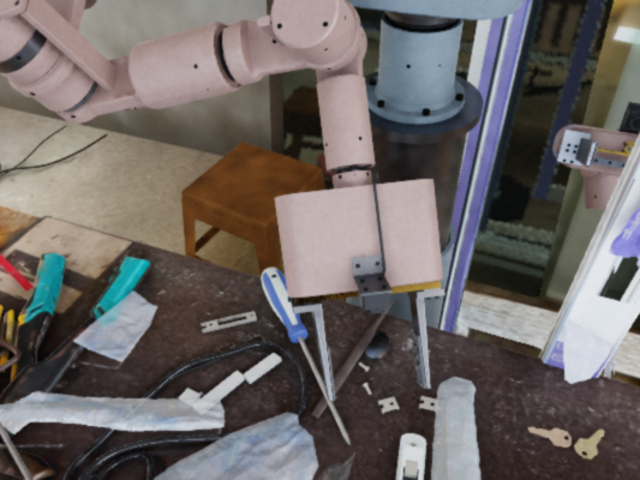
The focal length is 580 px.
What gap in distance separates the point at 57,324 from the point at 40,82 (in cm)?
33.9

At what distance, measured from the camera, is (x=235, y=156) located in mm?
1738

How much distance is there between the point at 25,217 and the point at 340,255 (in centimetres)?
62.4

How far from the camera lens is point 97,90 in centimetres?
58.8

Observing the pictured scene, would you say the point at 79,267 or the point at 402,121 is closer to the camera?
the point at 402,121

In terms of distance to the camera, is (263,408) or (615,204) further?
(263,408)

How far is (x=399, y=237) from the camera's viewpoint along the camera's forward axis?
0.532 metres

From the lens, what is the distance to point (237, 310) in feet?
2.479

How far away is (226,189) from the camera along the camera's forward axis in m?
1.622

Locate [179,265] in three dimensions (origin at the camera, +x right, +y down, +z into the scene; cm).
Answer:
(-20.1, 3.7, 81.8)

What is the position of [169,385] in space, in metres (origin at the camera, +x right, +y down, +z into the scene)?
(-0.176, 0.171, 0.672)

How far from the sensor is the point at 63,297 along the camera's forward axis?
0.778 m

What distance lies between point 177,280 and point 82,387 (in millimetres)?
190

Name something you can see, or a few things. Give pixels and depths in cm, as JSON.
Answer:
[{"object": "white window lock", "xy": [408, 453], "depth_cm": 59.1}, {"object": "narrow crumpled whitish strip", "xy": [113, 418], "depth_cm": 60.6}, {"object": "long translucent package", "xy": [453, 418], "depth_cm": 61.6}]

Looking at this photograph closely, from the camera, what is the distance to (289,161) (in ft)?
5.622

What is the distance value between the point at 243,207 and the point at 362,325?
0.892 metres

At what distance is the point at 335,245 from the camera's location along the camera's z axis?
52.7cm

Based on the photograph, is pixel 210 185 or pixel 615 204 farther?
pixel 210 185
